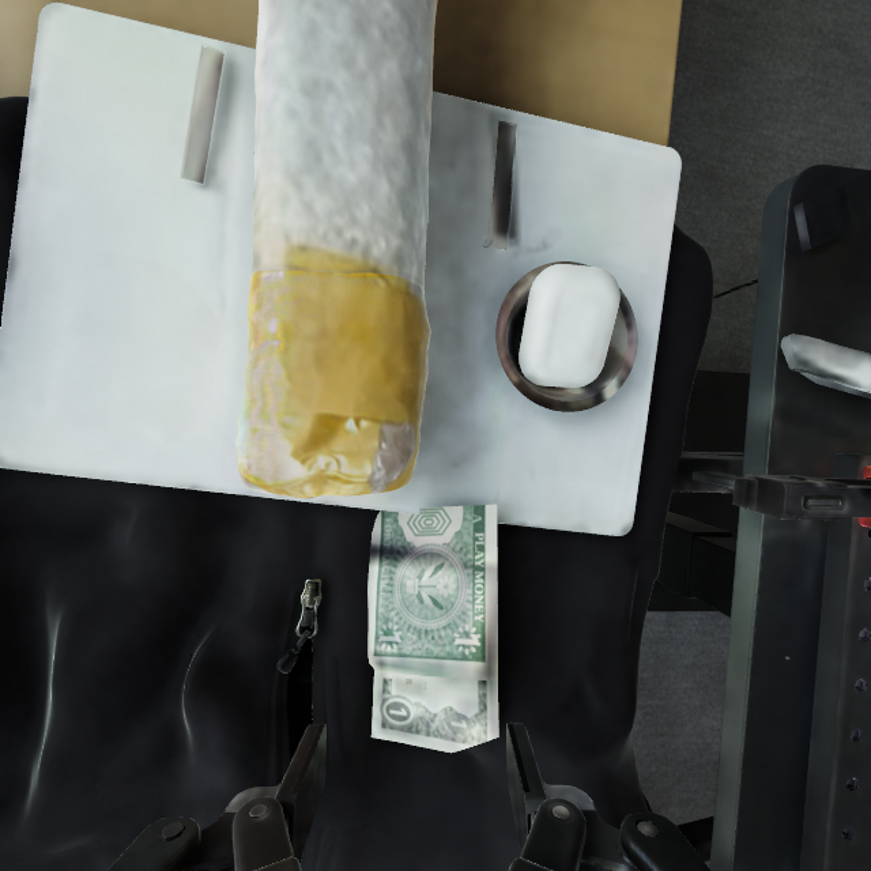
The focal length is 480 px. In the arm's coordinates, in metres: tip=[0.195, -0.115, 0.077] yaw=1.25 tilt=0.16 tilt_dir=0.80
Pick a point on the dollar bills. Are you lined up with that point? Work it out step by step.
Dollar bills: pixel (423, 682)
Spot straight below the gripper: (402, 646)
Offset right in the image ≈ 0.010 m
Offset up in the image ≈ -0.017 m
Image right, in the arm's axes = (cos(yaw), sin(yaw)) = (cos(1.25), sin(1.25)) = (0.315, 0.949)
Image up, in the arm's axes = (-sin(yaw), cos(yaw)) = (-0.949, 0.315)
Move = offset right × image right + offset up × image up = 0.010 × (0.315, 0.949) + (-0.017) × (-0.949, 0.315) = (0.019, 0.004) m
Target = tip + move = (0.195, -0.115) + (0.019, 0.004) = (0.214, -0.111) m
Length of the move = √(0.019² + 0.004²) = 0.019 m
Lined up (within 0.02 m)? 0.019 < 0.02, so yes
